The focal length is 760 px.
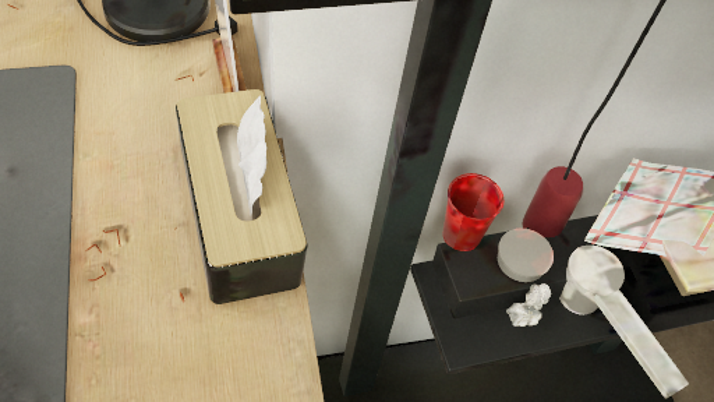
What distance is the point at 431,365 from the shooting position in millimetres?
1506

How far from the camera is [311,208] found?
1099 millimetres

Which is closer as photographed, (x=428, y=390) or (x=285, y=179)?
(x=285, y=179)

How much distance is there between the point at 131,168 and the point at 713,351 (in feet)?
4.394

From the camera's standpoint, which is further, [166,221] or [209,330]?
[166,221]

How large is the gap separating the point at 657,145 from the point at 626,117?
10.8 centimetres

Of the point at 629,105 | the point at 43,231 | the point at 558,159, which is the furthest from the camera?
the point at 558,159

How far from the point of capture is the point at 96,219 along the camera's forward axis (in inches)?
34.13

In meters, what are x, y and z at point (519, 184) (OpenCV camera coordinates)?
(0.247, -0.024, 1.155)

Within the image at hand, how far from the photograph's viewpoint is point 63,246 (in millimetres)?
840

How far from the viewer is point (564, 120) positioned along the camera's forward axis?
41.16 inches

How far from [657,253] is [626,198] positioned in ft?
0.271

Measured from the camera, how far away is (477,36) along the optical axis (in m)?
0.732

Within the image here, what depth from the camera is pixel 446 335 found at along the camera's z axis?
3.323 feet

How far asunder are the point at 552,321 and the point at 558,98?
0.991 ft

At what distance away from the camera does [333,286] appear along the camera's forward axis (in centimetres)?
130.1

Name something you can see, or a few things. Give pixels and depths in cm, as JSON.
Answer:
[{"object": "tissue box", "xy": [198, 136], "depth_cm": 84.2}]

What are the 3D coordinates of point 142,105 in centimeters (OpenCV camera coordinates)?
(-27.5, -12.3, 97.3)
